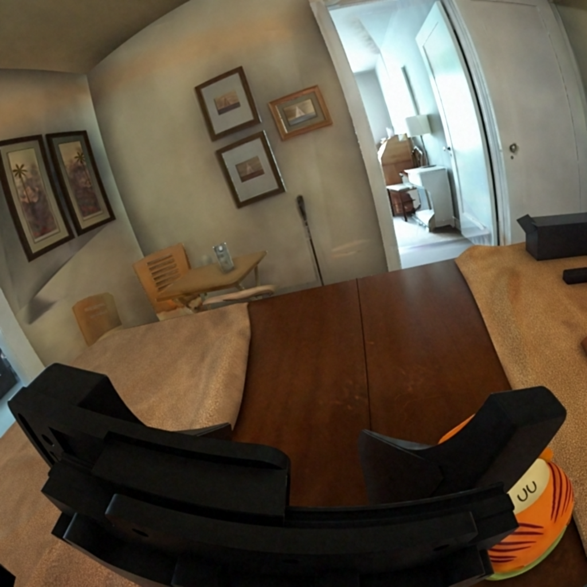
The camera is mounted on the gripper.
Prompt: How far do you reckon the black bar at column 582, row 278 is from the long black box at column 572, row 231? Give it in cm.
Response: 11.4 cm.

Prompt: distance camera the black bar at column 582, row 278
Give it in cm.
Response: 28.1 cm.

Prompt: Find the depth of the spot at pixel column 89, row 332. Give it in cm.
Response: 141.4 cm.

Prompt: Work out how far the spot at pixel column 308, row 301 is from the spot at pixel column 268, row 199. Give it in cm.
Response: 142.0 cm.

Prompt: What is the depth value of the long black box at column 572, row 231? Give it in cm.
Response: 33.1 cm.

Prompt: Need depth of the spot at pixel column 149, row 300 from the camera. Give it in cm.
Response: 181.1 cm.

